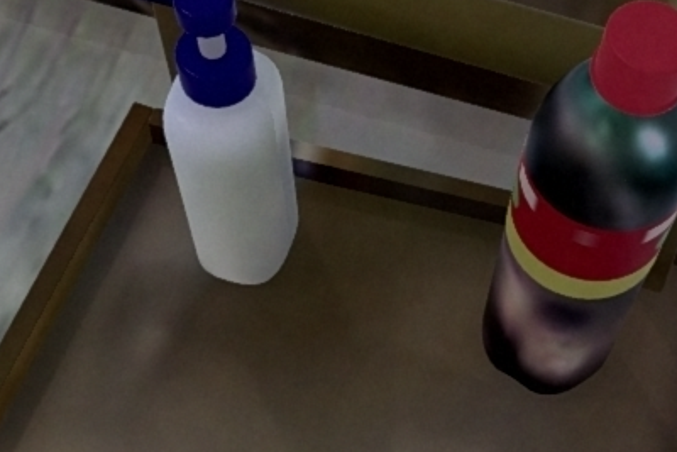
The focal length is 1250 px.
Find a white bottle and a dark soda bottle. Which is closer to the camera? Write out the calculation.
White bottle: pixel (227, 163), depth ≈ 50.1 cm
Dark soda bottle: pixel (611, 185), depth ≈ 42.5 cm
Comparison: 42.5 < 50.1
Answer: dark soda bottle
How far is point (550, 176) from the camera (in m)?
0.44
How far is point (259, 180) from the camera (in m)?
0.52
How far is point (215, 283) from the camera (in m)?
0.59
